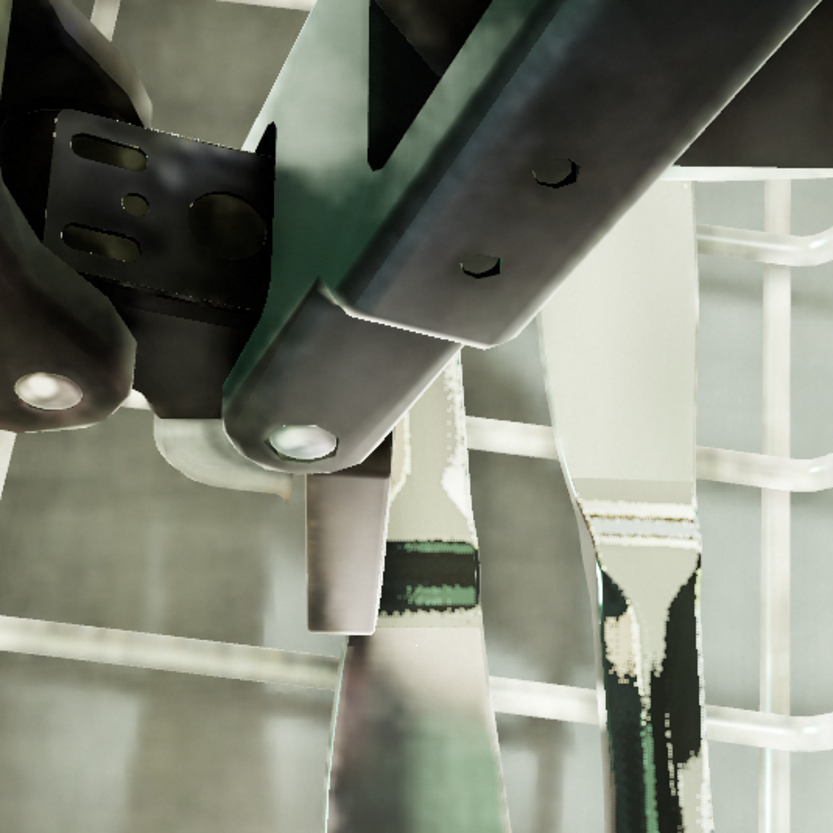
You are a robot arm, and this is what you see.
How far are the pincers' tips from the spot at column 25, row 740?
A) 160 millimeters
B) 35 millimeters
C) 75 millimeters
C)
